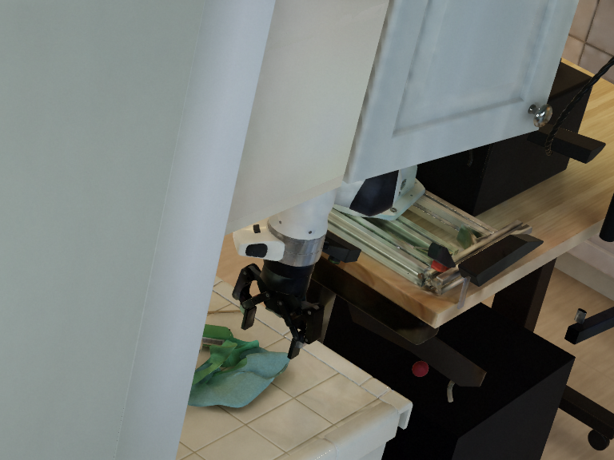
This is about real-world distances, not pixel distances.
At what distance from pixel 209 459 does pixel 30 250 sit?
842 millimetres

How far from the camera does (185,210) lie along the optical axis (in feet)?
6.075

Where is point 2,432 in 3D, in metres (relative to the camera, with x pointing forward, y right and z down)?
(1.781, -0.310, 0.206)

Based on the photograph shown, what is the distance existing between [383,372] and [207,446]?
3.961 feet

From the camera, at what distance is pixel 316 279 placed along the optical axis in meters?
3.153

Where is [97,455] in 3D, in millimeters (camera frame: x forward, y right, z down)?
(1948, -234, 252)

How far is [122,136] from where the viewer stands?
1700 millimetres

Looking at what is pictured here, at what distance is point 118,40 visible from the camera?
162.3 cm

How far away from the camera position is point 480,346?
12.492ft

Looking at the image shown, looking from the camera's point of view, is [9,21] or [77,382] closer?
[9,21]

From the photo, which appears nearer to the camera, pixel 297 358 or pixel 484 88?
pixel 484 88

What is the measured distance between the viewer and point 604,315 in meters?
2.608

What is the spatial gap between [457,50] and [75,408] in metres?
0.708

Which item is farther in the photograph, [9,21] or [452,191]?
[452,191]

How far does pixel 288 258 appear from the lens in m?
2.514

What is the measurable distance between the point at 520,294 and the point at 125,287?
93.62 inches

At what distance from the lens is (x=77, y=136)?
1.643m
